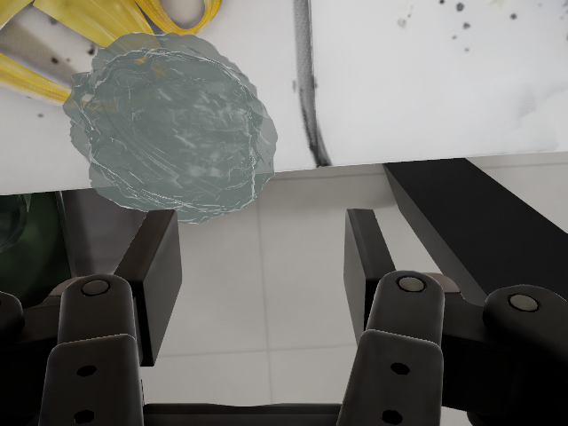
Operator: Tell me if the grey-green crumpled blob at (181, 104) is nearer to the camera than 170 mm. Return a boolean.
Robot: False
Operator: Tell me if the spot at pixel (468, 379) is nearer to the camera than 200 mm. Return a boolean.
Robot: True
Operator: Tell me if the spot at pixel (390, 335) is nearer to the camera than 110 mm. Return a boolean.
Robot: True
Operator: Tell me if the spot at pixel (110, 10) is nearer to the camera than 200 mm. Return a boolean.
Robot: False
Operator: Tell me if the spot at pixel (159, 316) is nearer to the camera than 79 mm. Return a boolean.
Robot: False
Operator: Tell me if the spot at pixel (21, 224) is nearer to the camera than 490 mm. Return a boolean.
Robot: False
